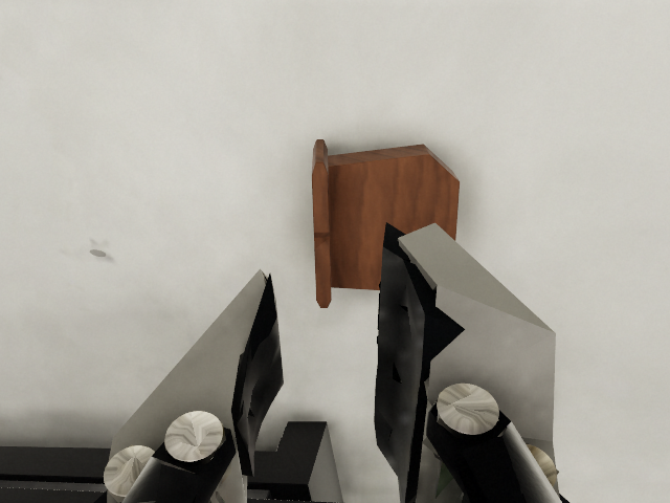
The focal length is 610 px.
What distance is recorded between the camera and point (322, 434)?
199 mm

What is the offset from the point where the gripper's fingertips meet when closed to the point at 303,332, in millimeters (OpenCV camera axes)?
(-9, 18, 61)

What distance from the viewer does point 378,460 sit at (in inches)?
8.28

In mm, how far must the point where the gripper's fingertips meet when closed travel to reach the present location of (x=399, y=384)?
30

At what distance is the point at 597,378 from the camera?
18.1 centimetres

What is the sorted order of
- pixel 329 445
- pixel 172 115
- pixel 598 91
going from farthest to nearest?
1. pixel 329 445
2. pixel 172 115
3. pixel 598 91

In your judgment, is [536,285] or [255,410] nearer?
[255,410]

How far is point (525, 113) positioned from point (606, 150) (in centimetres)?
2.2

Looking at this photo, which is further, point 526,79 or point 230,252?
point 230,252

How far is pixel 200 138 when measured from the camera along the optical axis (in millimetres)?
173

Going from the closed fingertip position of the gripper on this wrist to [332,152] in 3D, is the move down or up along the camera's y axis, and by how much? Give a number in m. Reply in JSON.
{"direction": "up", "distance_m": 0.035}

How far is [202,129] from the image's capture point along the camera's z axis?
0.172 meters

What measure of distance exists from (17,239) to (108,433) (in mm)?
82

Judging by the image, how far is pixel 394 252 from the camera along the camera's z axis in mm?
99

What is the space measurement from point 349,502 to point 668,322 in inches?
4.86

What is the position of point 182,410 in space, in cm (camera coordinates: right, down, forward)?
(-2.5, 2.6, 9.8)

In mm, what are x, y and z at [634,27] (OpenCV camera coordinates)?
(69, -51, 142)

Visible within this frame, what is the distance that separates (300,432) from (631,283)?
11.0cm

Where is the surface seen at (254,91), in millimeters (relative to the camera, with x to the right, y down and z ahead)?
(-22, -43, 164)

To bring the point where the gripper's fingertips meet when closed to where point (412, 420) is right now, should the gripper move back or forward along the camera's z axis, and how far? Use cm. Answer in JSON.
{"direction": "back", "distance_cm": 3.5}

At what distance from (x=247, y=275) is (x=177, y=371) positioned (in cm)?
8.6

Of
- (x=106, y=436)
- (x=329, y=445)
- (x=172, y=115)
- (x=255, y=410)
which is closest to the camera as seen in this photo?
(x=255, y=410)

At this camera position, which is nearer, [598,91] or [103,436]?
[598,91]

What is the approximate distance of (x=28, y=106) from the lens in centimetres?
17.9

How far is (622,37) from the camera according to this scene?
0.469ft

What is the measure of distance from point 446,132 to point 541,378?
0.284 feet

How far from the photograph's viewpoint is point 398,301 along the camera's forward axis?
10.4cm
